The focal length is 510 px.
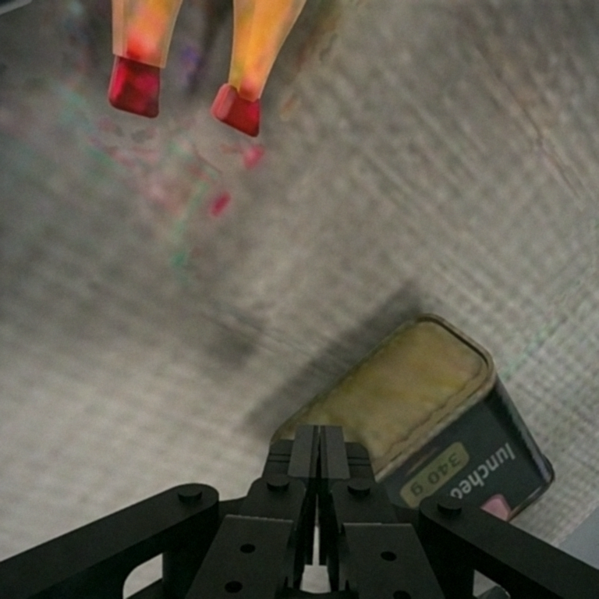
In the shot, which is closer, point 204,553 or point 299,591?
point 299,591

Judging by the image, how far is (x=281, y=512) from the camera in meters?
0.100

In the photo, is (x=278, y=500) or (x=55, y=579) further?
(x=278, y=500)

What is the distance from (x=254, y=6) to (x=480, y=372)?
0.133 meters

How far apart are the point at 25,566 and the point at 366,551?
55 millimetres

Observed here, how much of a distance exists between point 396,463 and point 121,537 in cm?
10.4

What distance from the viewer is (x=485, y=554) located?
8.9 centimetres

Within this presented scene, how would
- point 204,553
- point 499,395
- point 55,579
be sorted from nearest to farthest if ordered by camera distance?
point 55,579, point 204,553, point 499,395

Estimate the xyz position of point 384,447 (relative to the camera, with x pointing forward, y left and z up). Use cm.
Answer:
(17.9, -3.0, -5.2)

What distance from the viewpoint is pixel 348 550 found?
8.2cm

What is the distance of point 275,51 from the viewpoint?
0.126 m

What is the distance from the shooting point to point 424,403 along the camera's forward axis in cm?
18.2

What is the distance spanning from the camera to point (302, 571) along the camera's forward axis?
0.110 metres

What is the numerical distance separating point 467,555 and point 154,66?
0.405 feet

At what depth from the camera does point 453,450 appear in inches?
7.13

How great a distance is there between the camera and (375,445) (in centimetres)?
18.2

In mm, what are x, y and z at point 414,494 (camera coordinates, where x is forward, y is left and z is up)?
(184, -42, -71)
